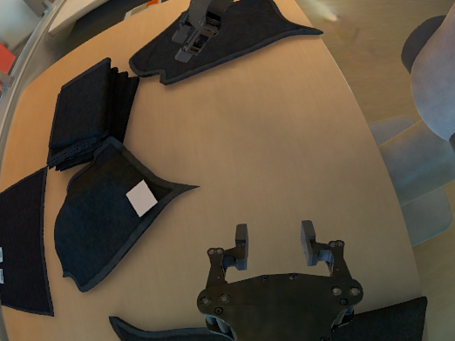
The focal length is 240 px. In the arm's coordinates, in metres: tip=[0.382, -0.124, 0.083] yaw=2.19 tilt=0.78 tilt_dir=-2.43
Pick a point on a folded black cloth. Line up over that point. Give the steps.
Folded black cloth: pixel (82, 94)
Spot straight below the gripper: (279, 238)
Offset right in the picture ≈ -0.321 m
Offset up in the picture ≈ 0.239 m
Picture right, in the arm's axes = (cos(yaw), sin(yaw)) = (cos(2.19), sin(2.19)) = (-0.580, 0.814)
Picture up, in the arm's axes = (-sin(yaw), cos(yaw)) = (-0.814, -0.580)
Move = offset right × picture right + offset up × picture up = -0.321 × (-0.580, 0.814) + 0.239 × (-0.814, -0.580) = (-0.008, -0.400) m
Goal = tip + move = (0.382, -0.124) + (-0.008, -0.400) = (0.374, -0.524) m
Distance to move = √((-0.008)² + (-0.400)²) = 0.400 m
Already lined up (within 0.02 m)? 0.400 ≥ 0.02, so no
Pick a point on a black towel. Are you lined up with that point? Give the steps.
Black towel: pixel (134, 198)
Spot straight below the gripper: (279, 238)
Offset right in the picture ≈ -0.184 m
Offset up in the picture ≈ 0.054 m
Picture right, in the arm's axes = (cos(yaw), sin(yaw)) = (cos(2.19), sin(2.19)) = (-0.580, 0.814)
Picture up, in the arm's axes = (-sin(yaw), cos(yaw)) = (-0.814, -0.580)
Move = offset right × picture right + offset up × picture up = -0.184 × (-0.580, 0.814) + 0.054 × (-0.814, -0.580) = (0.063, -0.181) m
Goal = tip + move = (0.382, -0.124) + (0.063, -0.181) = (0.445, -0.305) m
Distance to move = √(0.063² + (-0.181)²) = 0.192 m
Lined up (within 0.02 m)? 0.192 ≥ 0.02, so no
